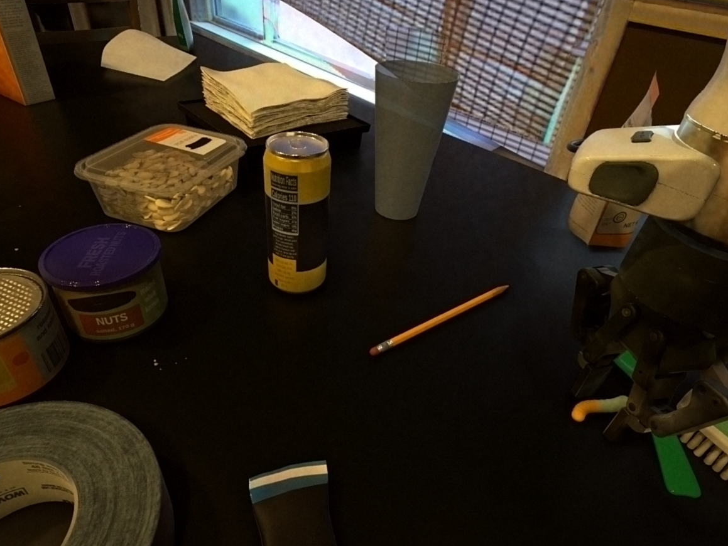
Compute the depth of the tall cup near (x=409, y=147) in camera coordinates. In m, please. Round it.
0.52 m
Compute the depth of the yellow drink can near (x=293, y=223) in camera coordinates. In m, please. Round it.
0.40 m
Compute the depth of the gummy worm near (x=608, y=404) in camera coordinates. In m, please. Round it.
0.37 m
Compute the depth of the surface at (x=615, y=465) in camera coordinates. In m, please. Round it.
0.33 m
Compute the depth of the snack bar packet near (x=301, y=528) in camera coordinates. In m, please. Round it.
0.26 m
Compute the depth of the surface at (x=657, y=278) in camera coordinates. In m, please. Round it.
0.26 m
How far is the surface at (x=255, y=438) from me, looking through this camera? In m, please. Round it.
0.32 m
